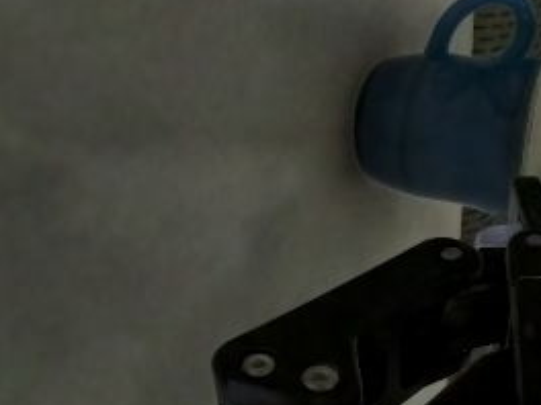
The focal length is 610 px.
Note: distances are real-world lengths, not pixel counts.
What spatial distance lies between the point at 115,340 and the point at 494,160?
130mm

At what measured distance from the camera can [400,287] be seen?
0.11 metres

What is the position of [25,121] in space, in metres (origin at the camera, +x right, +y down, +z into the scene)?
(-0.050, -0.015, 0.117)

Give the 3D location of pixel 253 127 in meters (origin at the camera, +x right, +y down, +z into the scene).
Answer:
(-0.005, -0.022, 0.180)

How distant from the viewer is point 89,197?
135 mm

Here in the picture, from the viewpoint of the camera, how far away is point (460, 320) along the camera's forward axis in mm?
116

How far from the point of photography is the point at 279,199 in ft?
0.66

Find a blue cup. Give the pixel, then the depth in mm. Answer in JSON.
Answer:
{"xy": [433, 150], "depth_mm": 205}

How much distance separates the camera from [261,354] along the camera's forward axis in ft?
0.30

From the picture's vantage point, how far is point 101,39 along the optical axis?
128 mm

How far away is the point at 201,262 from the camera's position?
0.17 m

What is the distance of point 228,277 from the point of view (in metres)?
0.18
